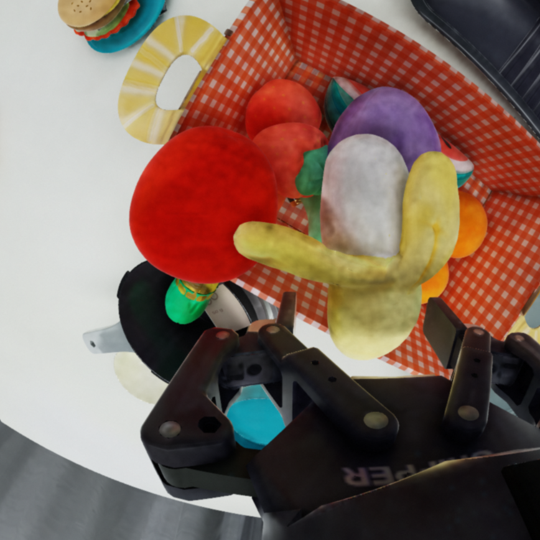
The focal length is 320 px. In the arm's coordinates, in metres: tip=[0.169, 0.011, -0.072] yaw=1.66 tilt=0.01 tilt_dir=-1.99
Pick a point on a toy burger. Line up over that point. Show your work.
Toy burger: pixel (107, 1)
Spot straight below the gripper: (358, 296)
Gap right in the image ≈ -0.209 m
Gap up in the image ≈ 0.224 m
Image right, in the arm's axes = (cos(yaw), sin(yaw)) = (cos(1.66), sin(1.66)) = (-0.089, 0.996)
Image up, in the arm's axes = (-sin(yaw), cos(yaw)) = (-0.996, -0.089)
Move = gap right * image right + gap up * image up = -0.209 * (-0.089, 0.996) + 0.224 * (-0.996, -0.089) = (-0.205, -0.228) m
Goal = tip + move = (0.169, 0.011) + (-0.205, -0.228) = (-0.036, -0.217) m
Distance to move = sqrt((-0.205)^2 + (-0.228)^2) = 0.307 m
Lined up before moving (within 0.02 m)? 0.307 >= 0.02, so no
